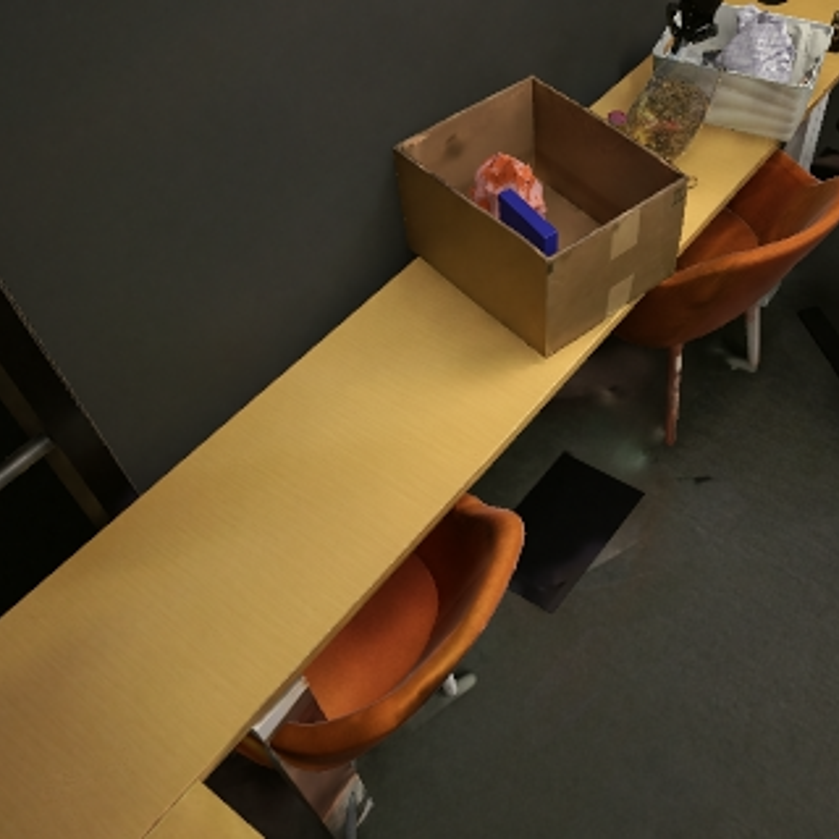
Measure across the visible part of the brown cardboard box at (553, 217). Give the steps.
True size ≈ 54.9 cm
Edge pixels: (436, 123), (645, 290)
Size in pixels = √((645 - 436)² + (290 - 123)²) = 268 px
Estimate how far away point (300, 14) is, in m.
1.500
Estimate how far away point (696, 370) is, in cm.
279.5
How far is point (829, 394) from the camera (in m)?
2.729
